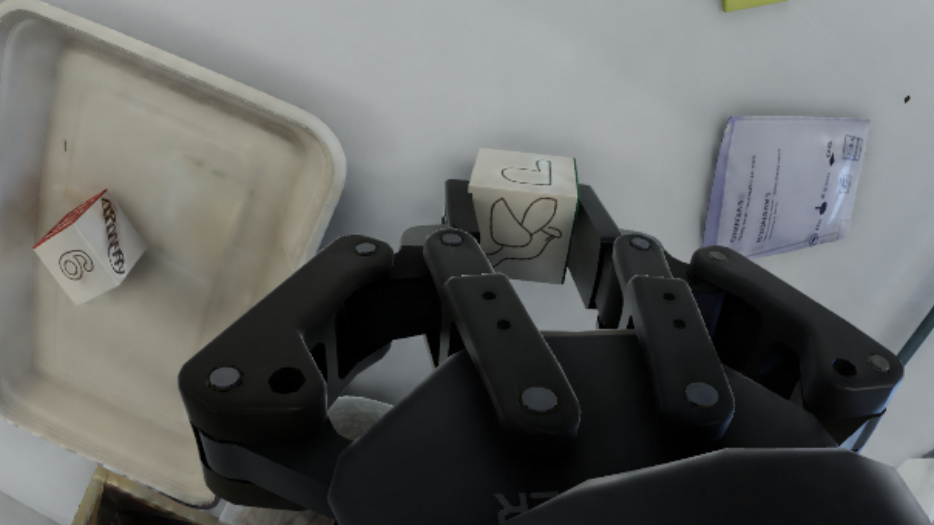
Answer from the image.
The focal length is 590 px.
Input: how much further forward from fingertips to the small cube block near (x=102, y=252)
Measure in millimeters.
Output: 15 millimeters
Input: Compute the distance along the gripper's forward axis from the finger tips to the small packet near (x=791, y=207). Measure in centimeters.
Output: 3.1 centimeters
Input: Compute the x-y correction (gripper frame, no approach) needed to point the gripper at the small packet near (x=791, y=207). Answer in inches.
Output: right 4.9 inches, down 0.5 inches
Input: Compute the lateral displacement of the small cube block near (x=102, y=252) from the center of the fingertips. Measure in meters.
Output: left 0.151 meters
